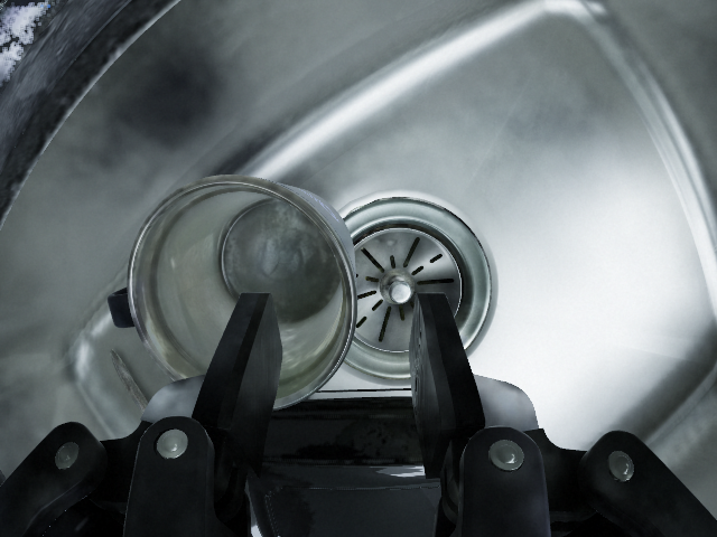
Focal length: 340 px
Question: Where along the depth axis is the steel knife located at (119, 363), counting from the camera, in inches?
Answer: 8.8 in, roughly.

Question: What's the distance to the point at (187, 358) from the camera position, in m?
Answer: It's 0.131 m away.

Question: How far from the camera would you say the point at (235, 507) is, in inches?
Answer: 1.9 in, roughly.

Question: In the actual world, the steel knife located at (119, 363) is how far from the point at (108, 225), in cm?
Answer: 13.9 cm

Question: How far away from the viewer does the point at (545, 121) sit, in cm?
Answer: The depth is 18.6 cm.

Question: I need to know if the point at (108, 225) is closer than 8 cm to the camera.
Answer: no

